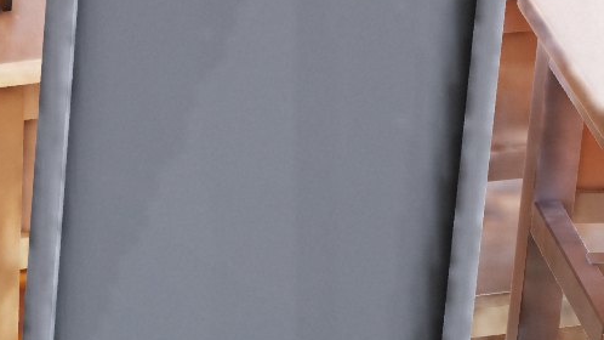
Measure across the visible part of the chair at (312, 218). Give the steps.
Physical size ≈ 35.0 cm
Endpoints: (33, 192), (481, 235)
Size in the image = √((481 − 33)² + (235 − 192)²) = 450 px
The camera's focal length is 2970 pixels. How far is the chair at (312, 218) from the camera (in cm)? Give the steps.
Depth = focal length × physical size ÷ size in the image = 2970 × 35.0 ÷ 450 = 231.0 cm
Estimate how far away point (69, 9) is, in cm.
228.9
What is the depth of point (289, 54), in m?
2.303
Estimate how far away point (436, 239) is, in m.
2.322
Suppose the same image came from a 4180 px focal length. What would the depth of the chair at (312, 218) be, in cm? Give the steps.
Depth = focal length × physical size ÷ size in the image = 4180 × 35.0 ÷ 450 = 325.1 cm
